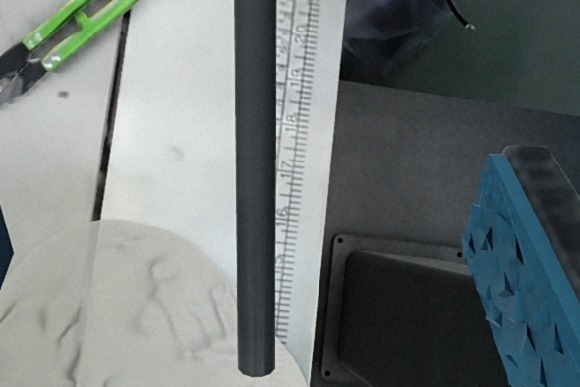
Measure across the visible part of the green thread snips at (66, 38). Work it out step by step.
Physical size ≈ 2.2 cm
Edge pixels: (50, 17), (76, 51)
Size in the image = √((76 - 50)² + (51 - 17)²) = 43 px
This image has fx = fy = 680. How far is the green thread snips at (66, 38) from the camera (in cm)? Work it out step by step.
Distance from the camera = focal length · physical size / size in the image = 680 · 2.2 / 43 = 34.8 cm
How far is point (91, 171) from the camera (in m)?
0.35
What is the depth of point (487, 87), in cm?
123.1
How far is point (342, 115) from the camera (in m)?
0.88
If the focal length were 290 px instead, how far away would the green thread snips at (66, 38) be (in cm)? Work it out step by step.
Distance from the camera = focal length · physical size / size in the image = 290 · 2.2 / 43 = 14.8 cm
